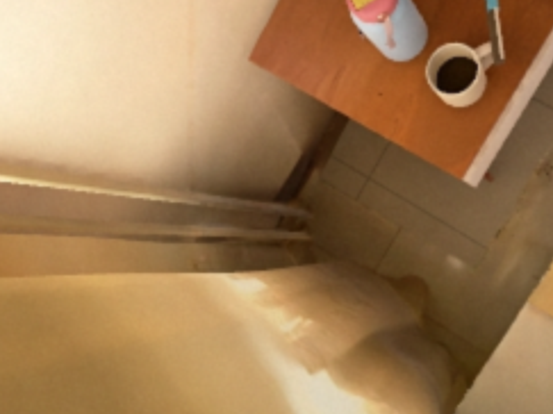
<question>distance camera the white coffee mug @ (449, 71)</question>
<answer>roughly 1.23 metres</answer>
<question>Who is nearer to the camera, the point at (301, 185) or the point at (504, 73)?</question>
<answer>the point at (504, 73)</answer>
<question>Report the point-to-point distance between the point at (376, 7) and the point at (317, 169).</question>
<answer>roughly 0.95 metres</answer>
